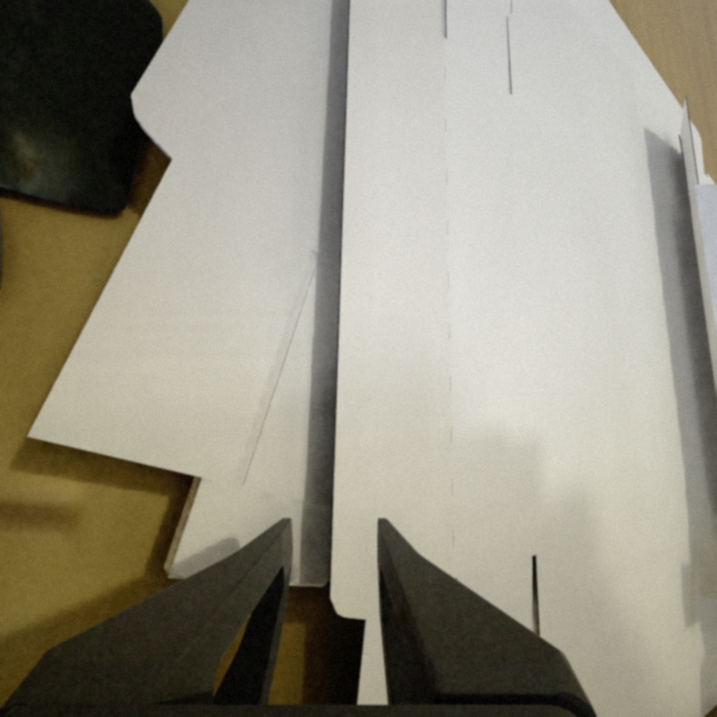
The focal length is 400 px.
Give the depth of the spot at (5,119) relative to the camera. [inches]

5.4in

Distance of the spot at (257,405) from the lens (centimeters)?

15.6cm

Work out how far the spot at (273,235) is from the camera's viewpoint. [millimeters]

169mm

